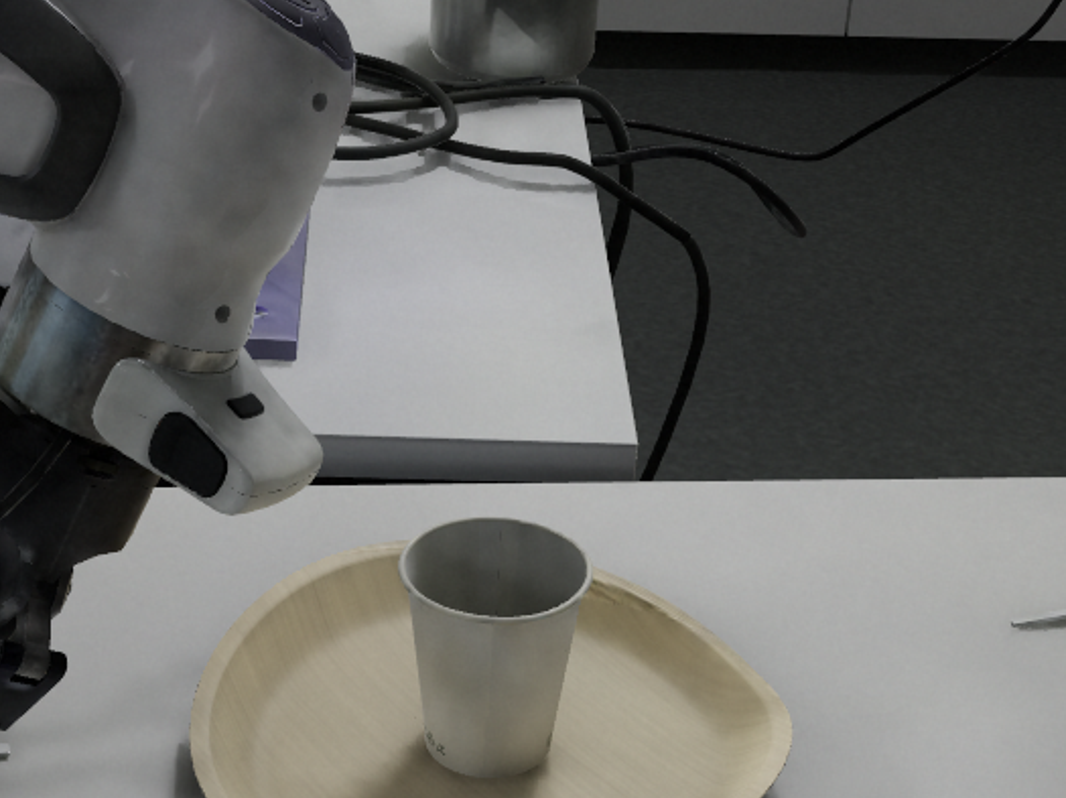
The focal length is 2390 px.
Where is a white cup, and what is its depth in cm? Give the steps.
Position in the image: (494, 677)
Opposite edges: (445, 767), (509, 517)
Span in the image = sqrt((509 - 445)^2 + (767 - 517)^2) = 258 px
Real span ≈ 10.8 cm
Depth = focal length * real span / span in the image = 2390 * 10.8 / 258 = 100.0 cm
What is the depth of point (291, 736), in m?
1.012
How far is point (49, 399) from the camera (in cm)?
87.3
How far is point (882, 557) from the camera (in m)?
1.178
